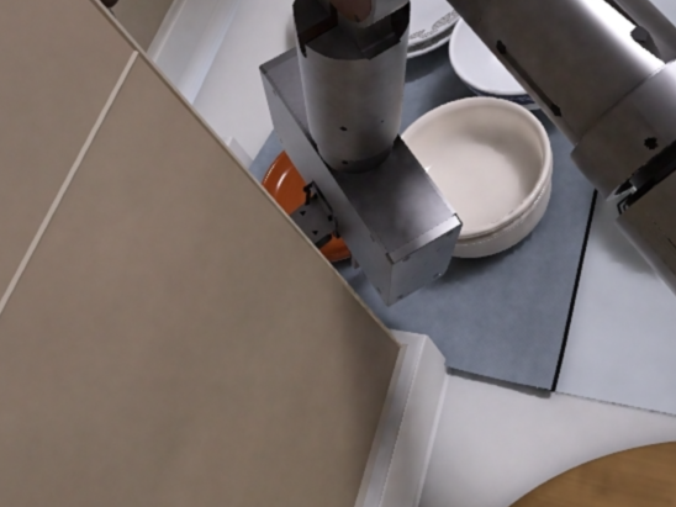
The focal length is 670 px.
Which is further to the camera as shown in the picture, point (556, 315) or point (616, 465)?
point (556, 315)

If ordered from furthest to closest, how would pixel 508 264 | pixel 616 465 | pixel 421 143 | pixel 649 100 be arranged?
pixel 421 143 → pixel 508 264 → pixel 616 465 → pixel 649 100

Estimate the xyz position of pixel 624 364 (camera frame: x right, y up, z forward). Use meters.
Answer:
(0.178, -0.069, 0.425)

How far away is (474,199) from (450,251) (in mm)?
133

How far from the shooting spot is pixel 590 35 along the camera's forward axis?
202mm

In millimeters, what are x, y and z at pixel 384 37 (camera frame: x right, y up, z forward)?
(18, 85, 265)

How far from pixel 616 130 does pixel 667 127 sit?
0.045ft

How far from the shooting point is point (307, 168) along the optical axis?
16.34 inches

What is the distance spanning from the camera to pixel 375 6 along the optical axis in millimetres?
228

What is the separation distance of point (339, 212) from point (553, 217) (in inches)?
7.10

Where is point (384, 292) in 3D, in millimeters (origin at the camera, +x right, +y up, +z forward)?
(28, -23, 402)

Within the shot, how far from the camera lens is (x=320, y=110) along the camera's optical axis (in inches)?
12.03

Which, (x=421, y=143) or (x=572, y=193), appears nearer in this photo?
(x=572, y=193)

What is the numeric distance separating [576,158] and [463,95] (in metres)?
0.38

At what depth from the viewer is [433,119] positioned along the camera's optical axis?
0.51 m

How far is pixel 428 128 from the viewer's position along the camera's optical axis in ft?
1.70

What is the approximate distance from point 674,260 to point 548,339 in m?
0.26

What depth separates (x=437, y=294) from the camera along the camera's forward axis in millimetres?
497

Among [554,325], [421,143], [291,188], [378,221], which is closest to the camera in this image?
[378,221]

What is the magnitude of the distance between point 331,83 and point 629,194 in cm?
28.7

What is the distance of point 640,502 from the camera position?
1.226ft

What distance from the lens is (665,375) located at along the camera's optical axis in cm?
41.4

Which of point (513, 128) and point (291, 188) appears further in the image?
point (291, 188)
